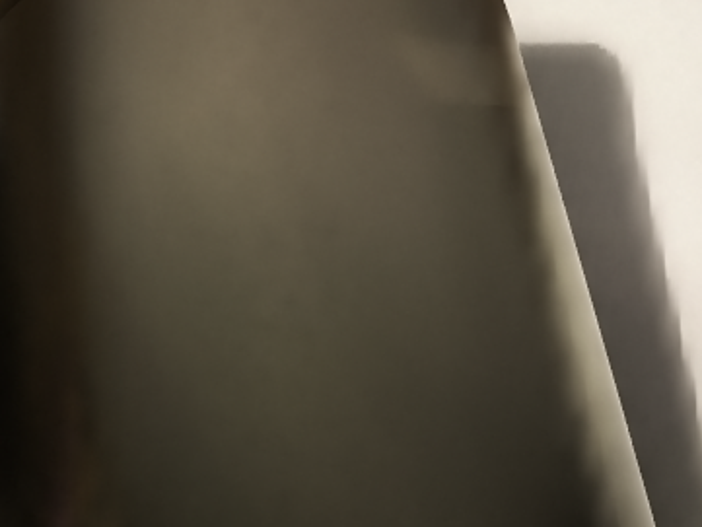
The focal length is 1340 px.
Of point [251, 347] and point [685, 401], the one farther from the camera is point [685, 401].
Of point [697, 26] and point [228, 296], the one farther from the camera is point [697, 26].
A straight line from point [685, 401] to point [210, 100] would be 3 inches long.
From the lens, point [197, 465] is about 4 inches away.
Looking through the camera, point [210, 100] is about 4 inches away.
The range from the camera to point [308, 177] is 4 inches.
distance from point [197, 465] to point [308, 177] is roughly 1 inch
